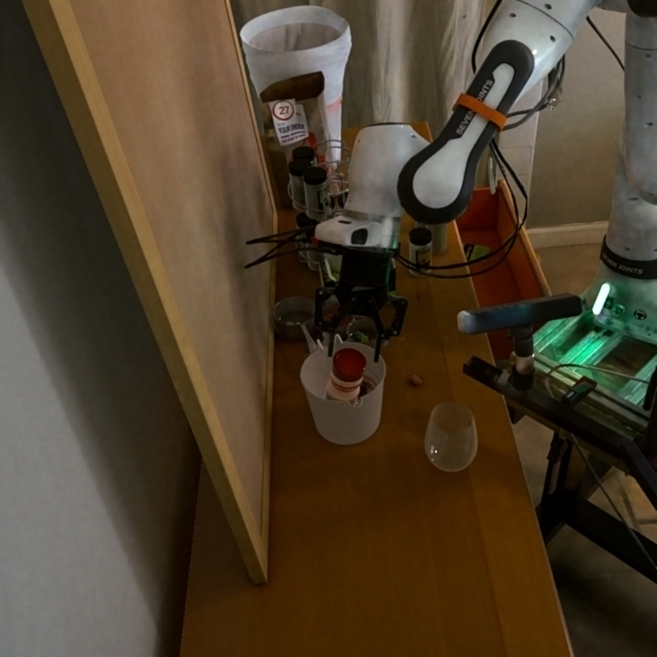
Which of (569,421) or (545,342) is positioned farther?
(545,342)

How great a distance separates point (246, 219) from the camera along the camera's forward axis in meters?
1.324

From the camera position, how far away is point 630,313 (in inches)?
57.26

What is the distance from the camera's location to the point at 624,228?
1.375 meters

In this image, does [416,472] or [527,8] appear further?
[416,472]

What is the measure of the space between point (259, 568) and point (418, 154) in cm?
58.8

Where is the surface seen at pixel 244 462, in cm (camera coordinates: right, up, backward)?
(-11.2, -17.8, -103.7)

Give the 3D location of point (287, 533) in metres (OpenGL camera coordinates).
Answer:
(-0.060, -0.297, -1.130)

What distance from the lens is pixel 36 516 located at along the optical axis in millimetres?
692

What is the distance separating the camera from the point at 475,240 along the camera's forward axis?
2.047 metres

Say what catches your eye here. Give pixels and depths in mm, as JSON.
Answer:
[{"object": "round container", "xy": [306, 307], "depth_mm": 1485}, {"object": "spice jar", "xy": [314, 200], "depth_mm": 1448}, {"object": "silver spice rack", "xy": [348, 167], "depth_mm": 1505}, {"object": "clear drinking glass", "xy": [440, 442], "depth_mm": 1137}]

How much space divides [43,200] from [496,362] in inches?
79.83

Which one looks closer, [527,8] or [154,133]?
[154,133]

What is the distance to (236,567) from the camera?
1.095 m

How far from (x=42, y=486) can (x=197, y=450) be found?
69.6cm

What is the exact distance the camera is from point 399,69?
239.6 centimetres

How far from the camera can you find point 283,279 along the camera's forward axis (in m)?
1.580

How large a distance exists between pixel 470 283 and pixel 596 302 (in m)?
0.238
